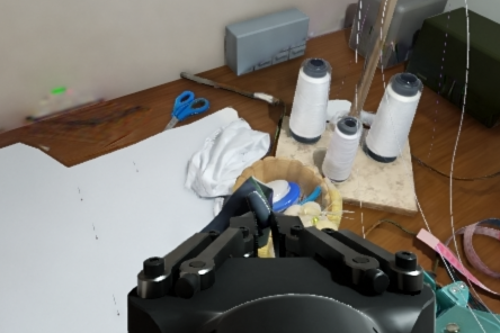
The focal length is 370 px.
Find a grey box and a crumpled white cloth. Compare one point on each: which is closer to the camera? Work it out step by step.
Grey box: pixel (257, 47), depth: about 86.8 cm
Crumpled white cloth: pixel (235, 146), depth: about 66.9 cm
Comparison: 66.9 < 86.8
Answer: crumpled white cloth
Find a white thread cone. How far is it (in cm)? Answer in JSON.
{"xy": [408, 96], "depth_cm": 57.8}
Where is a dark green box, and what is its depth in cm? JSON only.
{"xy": [499, 71], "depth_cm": 71.0}
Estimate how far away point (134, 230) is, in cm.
58.0
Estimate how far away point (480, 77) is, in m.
0.75
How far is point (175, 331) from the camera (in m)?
0.10
